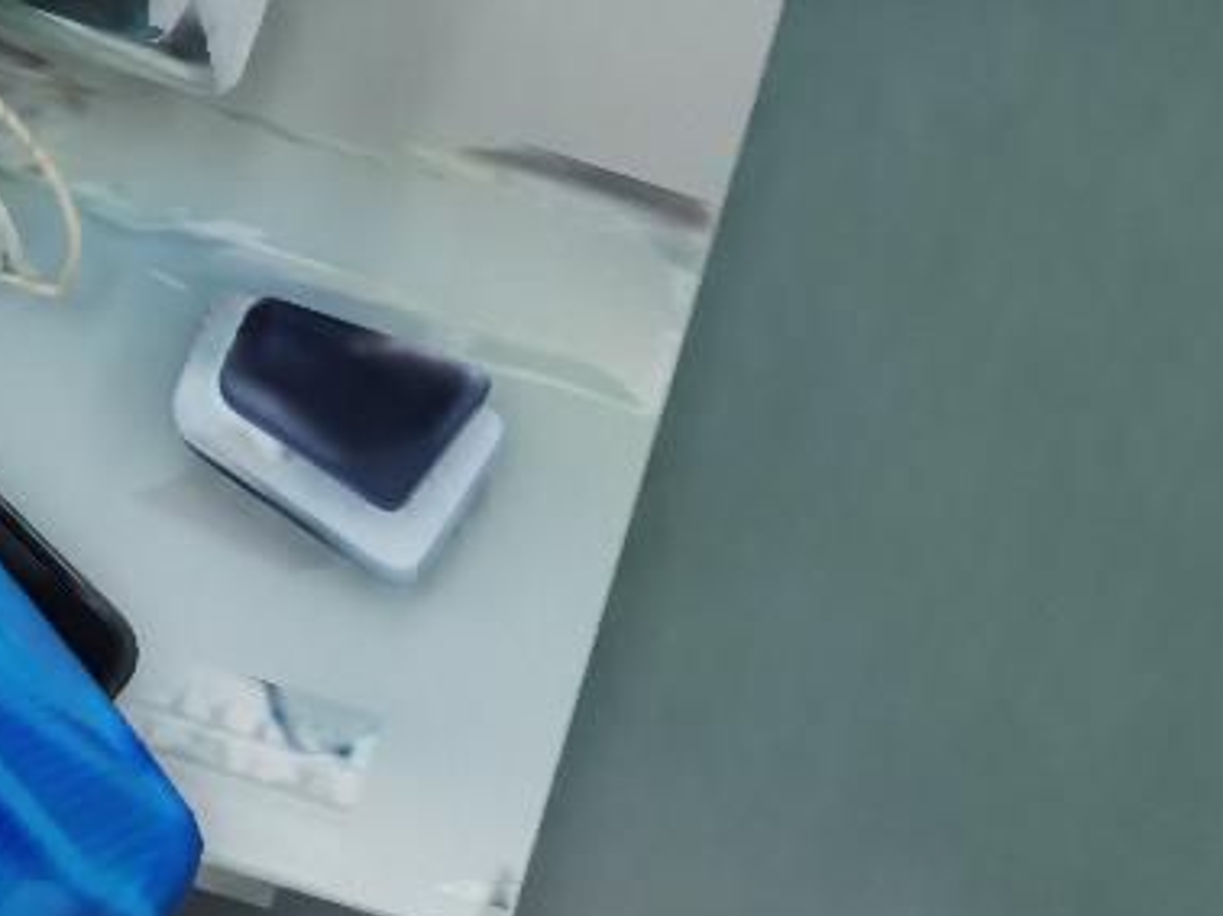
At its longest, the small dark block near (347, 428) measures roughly two inches.
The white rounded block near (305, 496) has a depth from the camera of seventeen inches.
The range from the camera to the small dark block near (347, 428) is sixteen inches.
